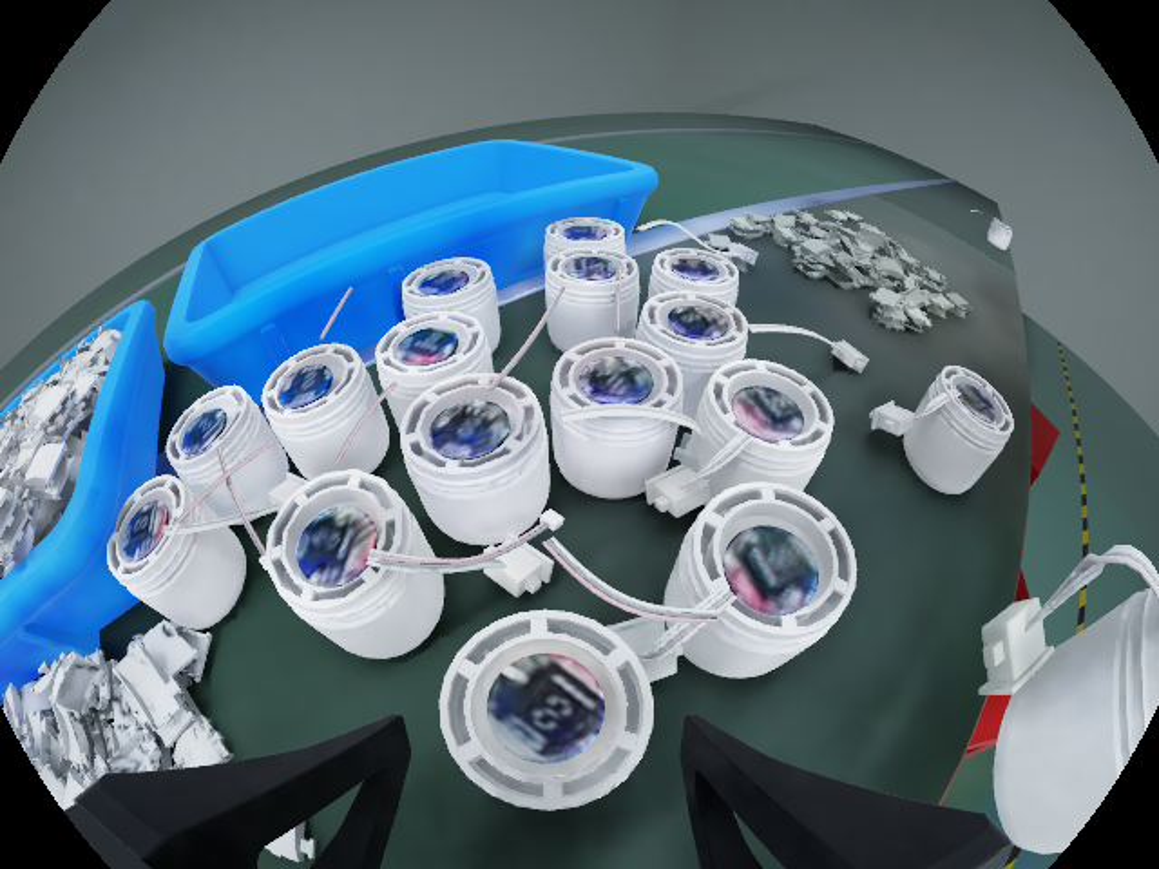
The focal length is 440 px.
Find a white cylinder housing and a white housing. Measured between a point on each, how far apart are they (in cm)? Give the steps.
White cylinder housing: at (536, 670), depth ≈ 9.7 cm
White housing: at (457, 431), depth ≈ 14.8 cm
Difference in the image plane ≈ 6.7 cm
Depth difference = 14.8 − 9.7 = 5.1 cm
Straight-line distance = √(difference in the image plane² + depth difference²) = √(6.7² + 5.1²) = 8.4 cm
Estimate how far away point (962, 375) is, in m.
0.177
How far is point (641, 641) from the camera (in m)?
0.120
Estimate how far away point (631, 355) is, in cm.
18.1
